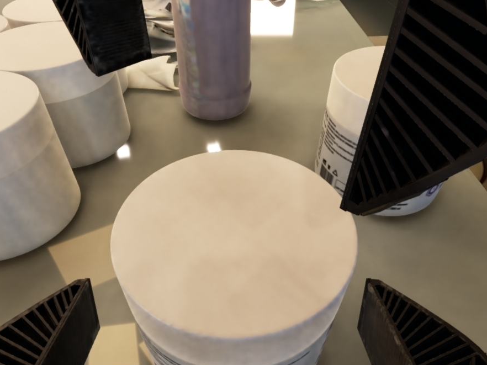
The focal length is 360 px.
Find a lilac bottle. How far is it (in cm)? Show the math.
Pixel: (210, 82)
Opposite edges: (176, 55), (250, 55)
Size in pixels = 250 − 176 = 74 px
Physical size ≈ 7.0 cm
Distance = focal length × physical size / size in pixels = 360 × 7.0 / 74 = 34.1 cm
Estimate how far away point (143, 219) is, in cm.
15.1
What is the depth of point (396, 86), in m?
0.064
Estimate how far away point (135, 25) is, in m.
0.140
